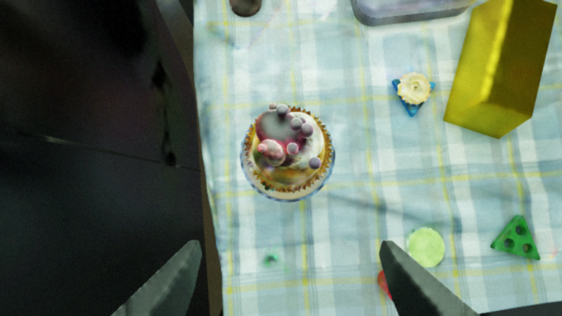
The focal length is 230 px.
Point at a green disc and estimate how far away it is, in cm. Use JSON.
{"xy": [429, 255], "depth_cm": 27.3}
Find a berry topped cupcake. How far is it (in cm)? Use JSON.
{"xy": [289, 155], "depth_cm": 15.7}
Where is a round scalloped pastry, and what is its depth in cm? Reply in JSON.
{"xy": [411, 88], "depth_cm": 28.7}
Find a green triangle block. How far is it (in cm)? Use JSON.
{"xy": [499, 242], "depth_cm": 27.3}
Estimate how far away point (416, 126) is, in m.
0.295
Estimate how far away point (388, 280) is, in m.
0.103
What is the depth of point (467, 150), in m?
0.292
